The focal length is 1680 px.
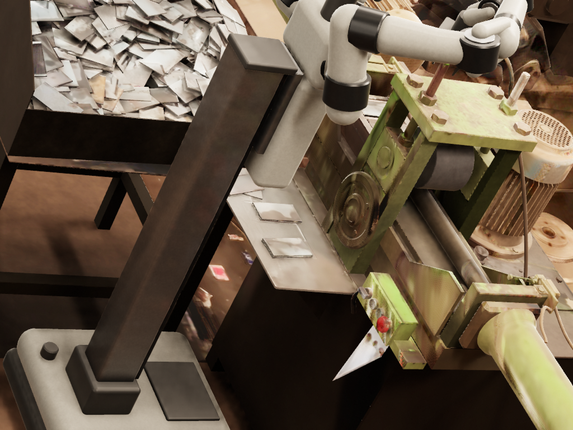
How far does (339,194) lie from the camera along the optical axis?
13.213 ft

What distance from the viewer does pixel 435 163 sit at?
3879 mm

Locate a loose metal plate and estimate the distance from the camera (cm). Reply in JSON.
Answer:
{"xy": [273, 214], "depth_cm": 404.5}

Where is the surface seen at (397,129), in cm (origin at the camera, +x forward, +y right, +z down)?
(391.8, 25.7, -19.8)

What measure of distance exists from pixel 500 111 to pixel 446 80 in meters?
0.145

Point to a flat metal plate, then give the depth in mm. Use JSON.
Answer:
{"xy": [111, 34], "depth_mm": 4147}

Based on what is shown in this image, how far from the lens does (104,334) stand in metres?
3.958

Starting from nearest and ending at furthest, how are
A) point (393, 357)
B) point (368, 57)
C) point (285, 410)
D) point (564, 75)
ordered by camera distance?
point (368, 57), point (393, 357), point (285, 410), point (564, 75)

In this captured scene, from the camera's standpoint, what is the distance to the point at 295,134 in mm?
3623

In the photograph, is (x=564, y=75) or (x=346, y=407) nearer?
(x=346, y=407)

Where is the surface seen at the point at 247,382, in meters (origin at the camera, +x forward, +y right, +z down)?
(4.448, -0.104, 0.443)

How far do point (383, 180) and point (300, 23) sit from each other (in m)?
0.493

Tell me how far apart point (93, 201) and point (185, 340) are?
0.798 m

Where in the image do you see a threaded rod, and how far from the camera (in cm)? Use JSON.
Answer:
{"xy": [437, 80], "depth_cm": 378.0}

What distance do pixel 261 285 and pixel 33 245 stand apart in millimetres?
730

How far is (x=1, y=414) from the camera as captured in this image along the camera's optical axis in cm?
417.0

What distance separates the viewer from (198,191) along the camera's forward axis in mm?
3678

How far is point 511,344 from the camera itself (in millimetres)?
3618

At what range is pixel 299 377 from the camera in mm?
4237
